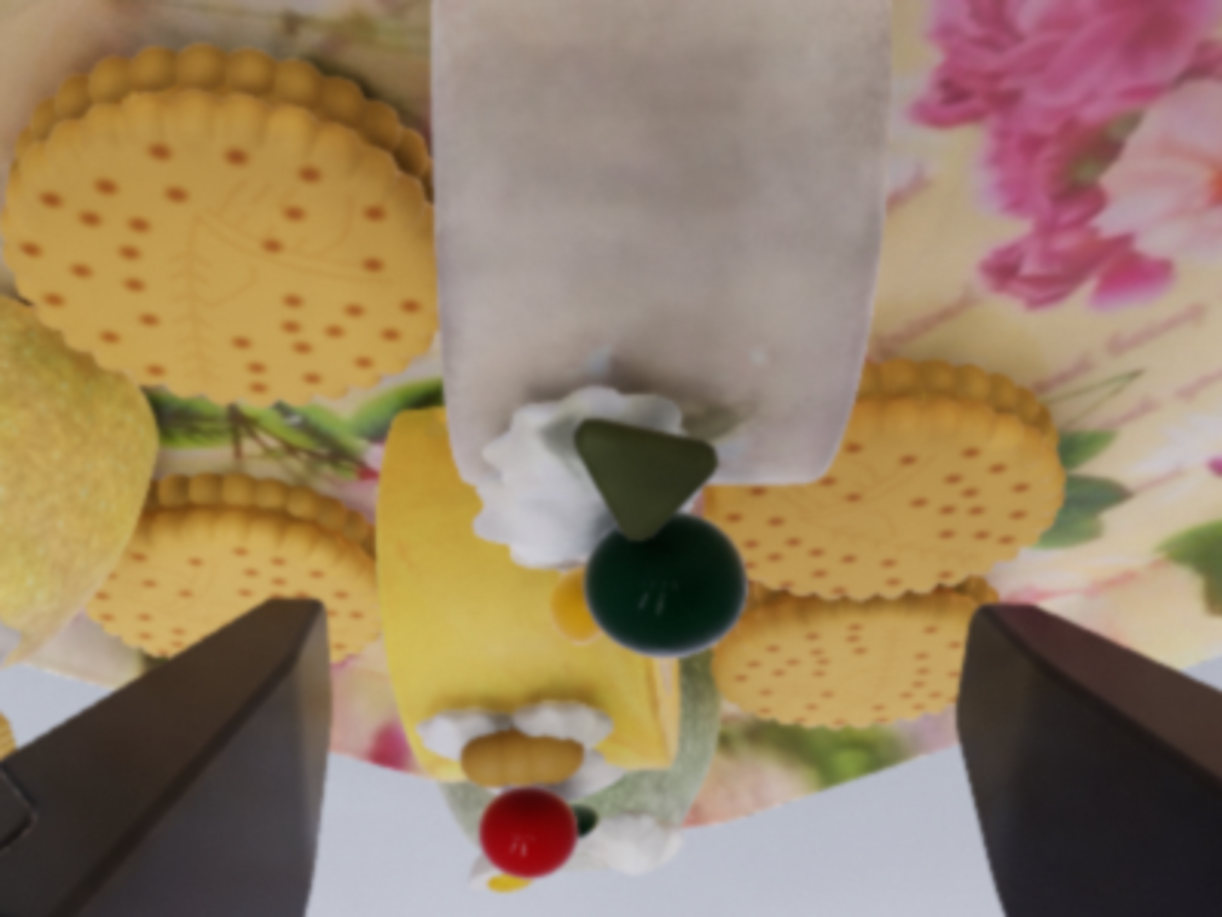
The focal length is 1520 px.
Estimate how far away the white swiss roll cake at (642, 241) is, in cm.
11.5
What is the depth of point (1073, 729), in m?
0.092
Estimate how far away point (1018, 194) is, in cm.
16.6
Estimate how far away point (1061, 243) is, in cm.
17.3
